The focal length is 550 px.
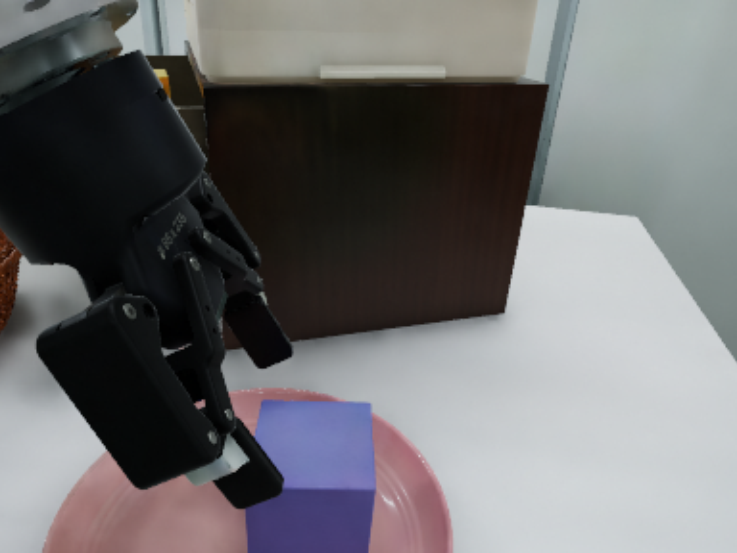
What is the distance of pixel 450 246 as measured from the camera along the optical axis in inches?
18.56

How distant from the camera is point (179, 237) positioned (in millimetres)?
218

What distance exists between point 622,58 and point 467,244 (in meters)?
0.87

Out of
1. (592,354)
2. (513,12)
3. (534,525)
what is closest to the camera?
(534,525)

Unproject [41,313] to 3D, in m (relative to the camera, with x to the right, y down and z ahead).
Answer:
(-0.293, 0.033, 0.482)

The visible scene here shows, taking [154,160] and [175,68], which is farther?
[175,68]

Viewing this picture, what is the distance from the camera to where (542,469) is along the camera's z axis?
356 millimetres

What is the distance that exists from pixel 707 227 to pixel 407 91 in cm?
78.4

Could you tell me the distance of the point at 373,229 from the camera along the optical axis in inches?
17.32

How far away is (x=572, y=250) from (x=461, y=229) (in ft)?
0.86

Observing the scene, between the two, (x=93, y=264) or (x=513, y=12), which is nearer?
(x=93, y=264)

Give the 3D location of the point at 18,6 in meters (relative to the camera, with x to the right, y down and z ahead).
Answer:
(-0.073, -0.056, 0.111)

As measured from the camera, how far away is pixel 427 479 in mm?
307

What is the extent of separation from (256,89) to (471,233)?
0.21 meters

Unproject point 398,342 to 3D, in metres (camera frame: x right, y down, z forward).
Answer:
(0.025, 0.057, 0.474)

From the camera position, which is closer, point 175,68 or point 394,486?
point 394,486

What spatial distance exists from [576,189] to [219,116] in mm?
1090

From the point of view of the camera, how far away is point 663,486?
13.78 inches

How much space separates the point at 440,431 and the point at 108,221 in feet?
0.91

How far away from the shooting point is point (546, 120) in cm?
137.4

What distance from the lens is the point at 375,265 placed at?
1.496 ft

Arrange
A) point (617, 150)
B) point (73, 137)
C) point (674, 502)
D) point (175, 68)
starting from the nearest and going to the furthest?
point (73, 137) < point (674, 502) < point (175, 68) < point (617, 150)

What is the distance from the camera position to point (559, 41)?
129.3 centimetres
